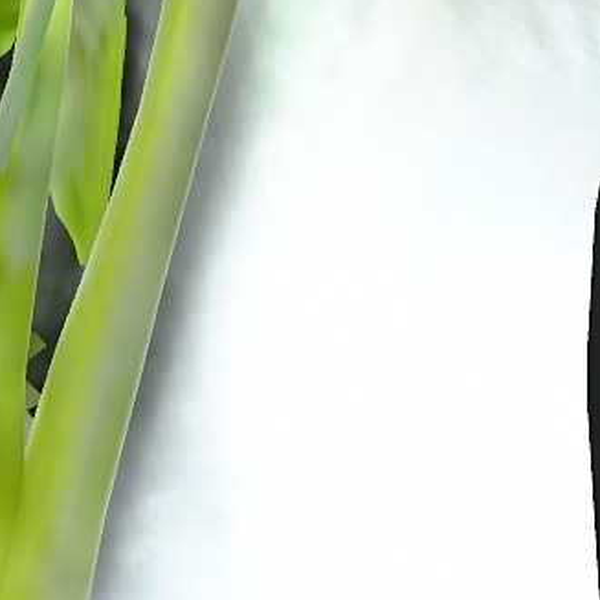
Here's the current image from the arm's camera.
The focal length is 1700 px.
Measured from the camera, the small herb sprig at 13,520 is 15 centimeters away.
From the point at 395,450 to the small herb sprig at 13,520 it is 4 centimeters.
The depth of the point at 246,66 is 16 centimeters.
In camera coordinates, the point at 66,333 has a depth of 14 centimeters.
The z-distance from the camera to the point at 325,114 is 16 centimeters.
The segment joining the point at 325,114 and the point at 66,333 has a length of 3 centimeters.
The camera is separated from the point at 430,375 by 16 centimeters.
